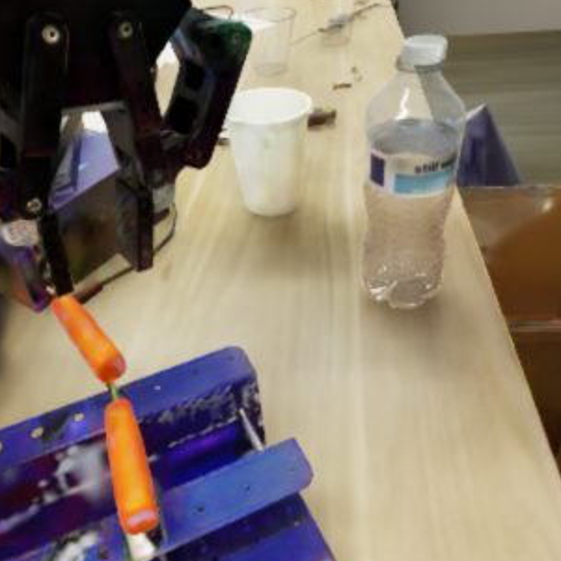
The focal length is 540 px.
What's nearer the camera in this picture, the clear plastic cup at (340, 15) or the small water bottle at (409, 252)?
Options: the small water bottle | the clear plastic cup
the small water bottle
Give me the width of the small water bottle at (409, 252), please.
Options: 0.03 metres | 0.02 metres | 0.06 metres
0.06 metres
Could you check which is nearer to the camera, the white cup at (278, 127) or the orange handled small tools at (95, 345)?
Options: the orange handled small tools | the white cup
the orange handled small tools
